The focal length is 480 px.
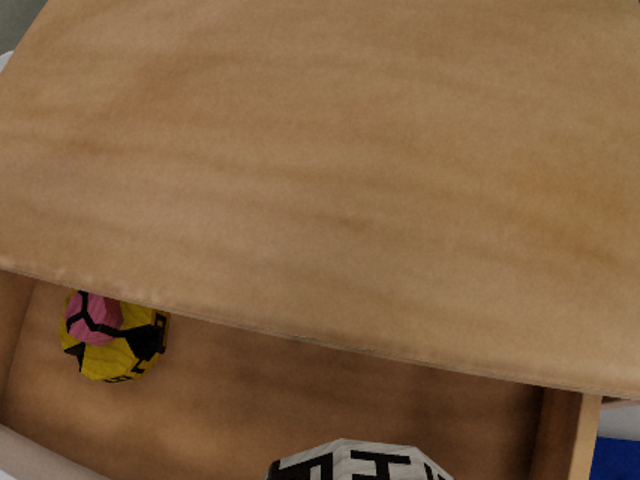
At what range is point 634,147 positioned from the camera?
146 mm

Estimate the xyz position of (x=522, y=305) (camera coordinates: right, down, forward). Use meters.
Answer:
(0.061, 0.019, 0.134)

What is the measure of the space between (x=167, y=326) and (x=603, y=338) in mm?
203

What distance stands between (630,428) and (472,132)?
274 millimetres

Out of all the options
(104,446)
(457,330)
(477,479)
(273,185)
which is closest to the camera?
(457,330)

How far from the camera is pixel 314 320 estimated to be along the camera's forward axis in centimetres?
14.4

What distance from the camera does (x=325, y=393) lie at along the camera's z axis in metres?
0.214

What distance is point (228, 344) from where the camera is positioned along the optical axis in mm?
232

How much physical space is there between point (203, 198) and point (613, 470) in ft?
1.049

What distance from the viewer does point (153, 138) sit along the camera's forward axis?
18.5 cm

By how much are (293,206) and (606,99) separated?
0.414 ft

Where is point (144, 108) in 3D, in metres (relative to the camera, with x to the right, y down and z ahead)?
(-0.076, -0.058, 0.193)

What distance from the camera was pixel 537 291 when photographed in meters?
0.135

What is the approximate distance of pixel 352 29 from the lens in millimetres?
188

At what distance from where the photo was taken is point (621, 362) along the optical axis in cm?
12.1

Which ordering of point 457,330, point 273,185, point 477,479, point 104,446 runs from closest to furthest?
point 457,330
point 273,185
point 477,479
point 104,446

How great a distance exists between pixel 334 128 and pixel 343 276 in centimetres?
5.6

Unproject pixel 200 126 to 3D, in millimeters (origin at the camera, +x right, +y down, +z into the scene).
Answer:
(-47, -45, 182)

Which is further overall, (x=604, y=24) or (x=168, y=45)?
(x=168, y=45)

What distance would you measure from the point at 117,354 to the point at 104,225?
0.080 m

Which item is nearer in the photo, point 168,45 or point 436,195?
point 436,195

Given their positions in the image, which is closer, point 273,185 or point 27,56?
point 273,185

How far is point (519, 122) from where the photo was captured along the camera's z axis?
0.158 meters
